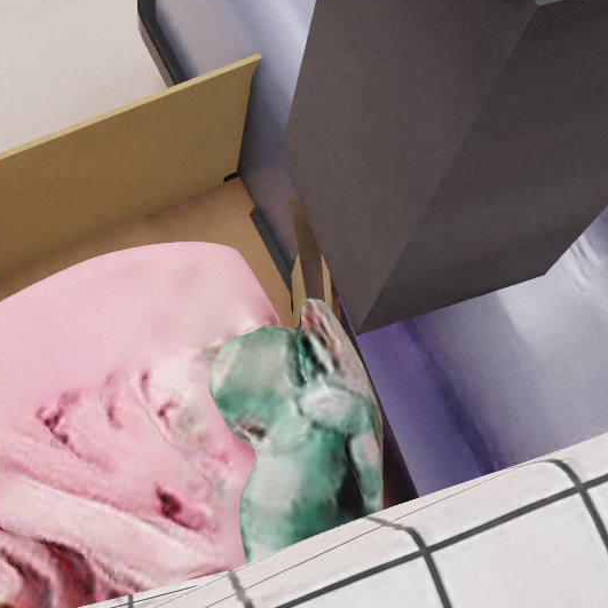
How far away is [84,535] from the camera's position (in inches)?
24.83

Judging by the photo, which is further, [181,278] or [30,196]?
[30,196]

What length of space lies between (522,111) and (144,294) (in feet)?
1.141

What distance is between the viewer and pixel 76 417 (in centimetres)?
65.2

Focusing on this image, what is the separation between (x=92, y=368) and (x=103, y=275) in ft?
0.221

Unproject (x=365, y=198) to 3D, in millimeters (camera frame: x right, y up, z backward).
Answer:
(34, 58, -550)

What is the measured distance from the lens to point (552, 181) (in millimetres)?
508

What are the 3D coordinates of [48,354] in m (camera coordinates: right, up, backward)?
(-0.171, -0.034, -0.663)

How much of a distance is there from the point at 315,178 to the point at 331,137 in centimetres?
5.4

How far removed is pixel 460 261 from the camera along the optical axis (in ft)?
1.895

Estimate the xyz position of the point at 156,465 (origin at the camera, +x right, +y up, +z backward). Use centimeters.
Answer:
(-9.6, -10.4, -64.8)

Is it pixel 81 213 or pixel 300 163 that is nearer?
pixel 300 163

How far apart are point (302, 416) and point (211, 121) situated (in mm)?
279

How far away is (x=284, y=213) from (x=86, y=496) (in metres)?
0.293

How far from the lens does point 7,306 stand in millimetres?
678

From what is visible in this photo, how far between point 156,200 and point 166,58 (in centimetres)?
15.7

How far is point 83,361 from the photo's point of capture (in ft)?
2.178

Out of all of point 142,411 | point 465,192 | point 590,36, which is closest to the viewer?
point 590,36

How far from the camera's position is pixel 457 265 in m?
0.581

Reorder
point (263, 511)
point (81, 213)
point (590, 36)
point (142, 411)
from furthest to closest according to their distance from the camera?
point (81, 213), point (142, 411), point (263, 511), point (590, 36)

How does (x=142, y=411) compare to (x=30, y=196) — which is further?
(x=30, y=196)

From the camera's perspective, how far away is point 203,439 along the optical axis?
2.155ft

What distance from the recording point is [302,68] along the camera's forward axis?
1.921 feet
